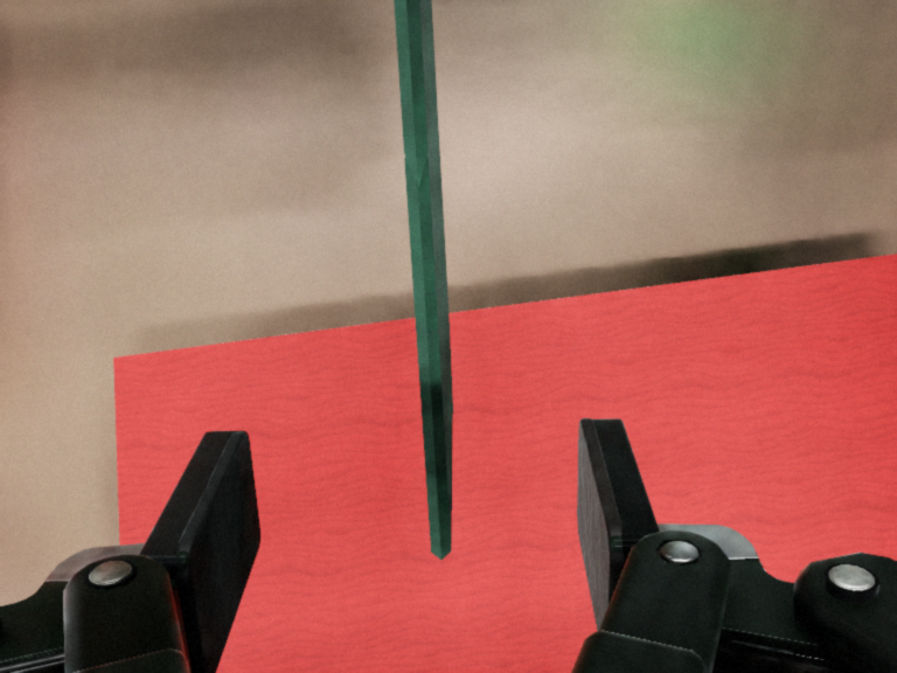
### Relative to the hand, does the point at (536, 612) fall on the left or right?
For the point at (536, 612), it's right.

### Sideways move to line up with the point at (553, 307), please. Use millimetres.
Best guess: 66 millimetres right.

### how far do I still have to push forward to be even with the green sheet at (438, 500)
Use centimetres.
1.8 centimetres or so.

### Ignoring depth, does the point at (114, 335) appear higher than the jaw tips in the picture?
Yes.

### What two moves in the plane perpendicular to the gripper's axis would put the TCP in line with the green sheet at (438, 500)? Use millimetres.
Move the gripper 3 millimetres right and 17 millimetres down.

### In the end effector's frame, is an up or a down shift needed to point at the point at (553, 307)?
In gripper coordinates, pointing straight at the point at (553, 307) requires the gripper to move down.

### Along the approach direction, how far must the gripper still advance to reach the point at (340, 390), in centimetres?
It's 38.2 centimetres.

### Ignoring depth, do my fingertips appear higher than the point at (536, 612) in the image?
Yes.

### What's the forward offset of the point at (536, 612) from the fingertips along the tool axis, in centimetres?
About 30.3 centimetres along the axis.

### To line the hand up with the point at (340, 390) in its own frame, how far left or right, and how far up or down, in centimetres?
The in-plane displacement from the gripper axis to the point at (340, 390) amounts to 6.0 centimetres left and 15.6 centimetres down.

